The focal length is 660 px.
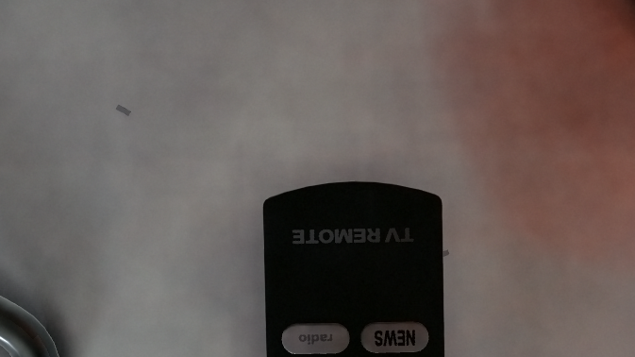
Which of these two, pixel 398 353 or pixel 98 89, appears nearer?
pixel 398 353

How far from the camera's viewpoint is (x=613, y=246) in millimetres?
192

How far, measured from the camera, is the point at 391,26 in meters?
0.190

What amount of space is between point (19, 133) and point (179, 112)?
4.6 centimetres

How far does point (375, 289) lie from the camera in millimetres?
136

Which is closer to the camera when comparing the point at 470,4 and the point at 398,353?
the point at 398,353

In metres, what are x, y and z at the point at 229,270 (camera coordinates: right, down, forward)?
(-0.025, 0.027, 0.192)

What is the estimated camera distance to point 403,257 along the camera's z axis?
0.445 ft

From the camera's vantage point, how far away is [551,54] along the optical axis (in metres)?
0.191

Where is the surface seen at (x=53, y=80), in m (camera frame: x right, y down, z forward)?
(-0.076, -0.028, 0.190)

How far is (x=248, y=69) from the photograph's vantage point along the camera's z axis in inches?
7.50

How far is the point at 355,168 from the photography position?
0.627 feet

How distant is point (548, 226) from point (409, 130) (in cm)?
4.9

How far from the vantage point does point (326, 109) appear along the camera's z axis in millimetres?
191

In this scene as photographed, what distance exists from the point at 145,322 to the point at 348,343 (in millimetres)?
80

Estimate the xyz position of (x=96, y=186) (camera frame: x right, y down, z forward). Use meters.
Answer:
(-0.064, 0.002, 0.191)

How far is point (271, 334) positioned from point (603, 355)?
11.1 cm

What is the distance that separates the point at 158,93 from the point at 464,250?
0.327 feet

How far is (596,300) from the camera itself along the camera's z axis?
0.631 ft

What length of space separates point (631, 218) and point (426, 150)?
6.4 cm
